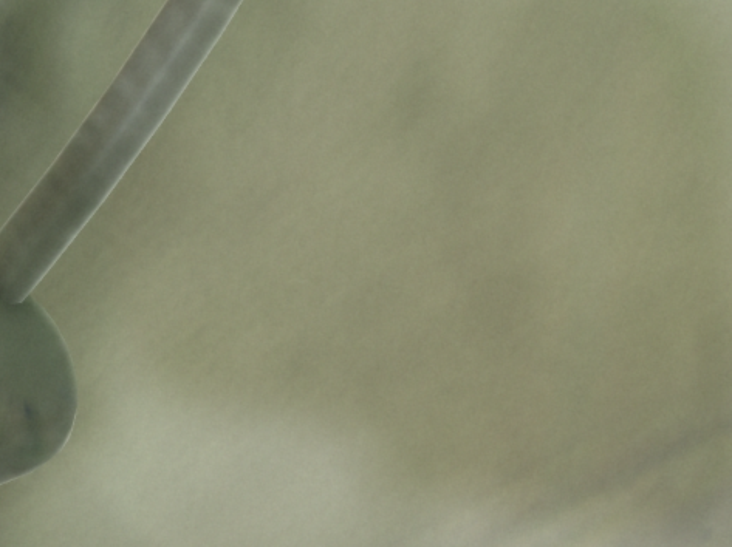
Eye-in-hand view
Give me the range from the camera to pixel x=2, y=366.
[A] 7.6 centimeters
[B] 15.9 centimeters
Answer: B
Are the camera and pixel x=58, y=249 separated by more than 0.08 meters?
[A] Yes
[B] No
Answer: A
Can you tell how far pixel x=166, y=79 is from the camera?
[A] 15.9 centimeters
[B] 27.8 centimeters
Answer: A
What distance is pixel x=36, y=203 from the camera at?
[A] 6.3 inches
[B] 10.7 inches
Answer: A
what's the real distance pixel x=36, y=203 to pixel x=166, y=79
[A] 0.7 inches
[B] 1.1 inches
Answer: A
